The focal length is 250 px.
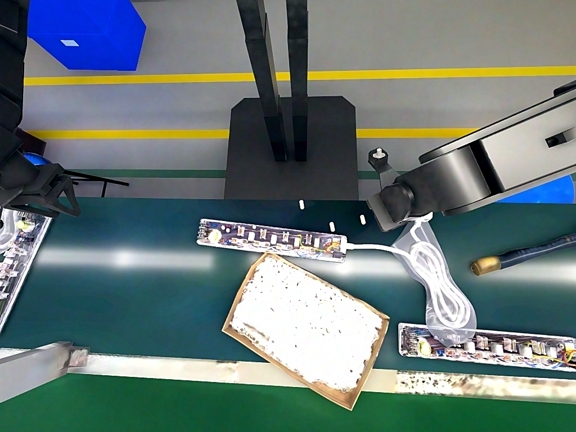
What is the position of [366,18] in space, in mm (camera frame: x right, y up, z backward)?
(498, 1252, -1590)

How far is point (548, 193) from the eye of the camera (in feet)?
2.86

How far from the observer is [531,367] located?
487 millimetres

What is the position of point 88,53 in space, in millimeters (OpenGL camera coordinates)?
(-1197, 978, -1503)

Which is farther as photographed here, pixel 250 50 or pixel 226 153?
pixel 226 153

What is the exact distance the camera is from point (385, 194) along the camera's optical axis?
15.37 inches

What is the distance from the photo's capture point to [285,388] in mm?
521

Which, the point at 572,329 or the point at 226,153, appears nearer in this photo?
the point at 572,329

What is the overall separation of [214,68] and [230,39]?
0.24 metres

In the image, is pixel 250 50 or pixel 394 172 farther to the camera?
pixel 250 50

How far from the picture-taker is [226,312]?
55.7cm

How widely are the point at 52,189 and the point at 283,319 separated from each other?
0.48m

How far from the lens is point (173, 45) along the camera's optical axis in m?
1.64

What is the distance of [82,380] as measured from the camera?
1.802ft

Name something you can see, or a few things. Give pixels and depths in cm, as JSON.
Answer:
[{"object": "white cable coil", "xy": [427, 265], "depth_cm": 52.8}, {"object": "power strip", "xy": [420, 346], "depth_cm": 48.9}, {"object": "long narrow electronic strip", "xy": [316, 248], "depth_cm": 54.9}, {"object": "shallow open-top box", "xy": [233, 307], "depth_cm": 52.6}]

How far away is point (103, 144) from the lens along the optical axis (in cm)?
151.5

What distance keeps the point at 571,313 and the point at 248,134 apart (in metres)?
1.19

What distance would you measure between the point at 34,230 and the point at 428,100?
1.79 metres
